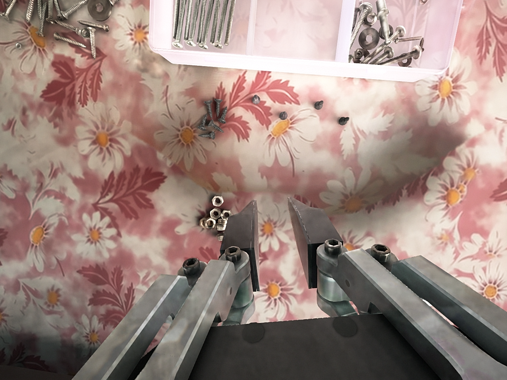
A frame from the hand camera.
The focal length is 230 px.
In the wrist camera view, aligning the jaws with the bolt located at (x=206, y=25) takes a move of 5.6 cm to the left and 12.4 cm up.
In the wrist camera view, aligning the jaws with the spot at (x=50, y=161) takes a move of 22.4 cm to the left and 0.1 cm up.
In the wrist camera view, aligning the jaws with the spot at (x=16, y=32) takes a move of 24.6 cm to the left and 12.3 cm up.
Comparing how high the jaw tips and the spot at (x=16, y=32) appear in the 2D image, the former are lower.
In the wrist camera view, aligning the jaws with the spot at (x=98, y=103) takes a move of 16.9 cm to the left and 5.7 cm up.
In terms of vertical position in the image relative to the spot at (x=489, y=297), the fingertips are further up.
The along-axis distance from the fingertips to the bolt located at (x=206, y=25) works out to 11.8 cm.
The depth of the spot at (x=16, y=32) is 22.1 cm.
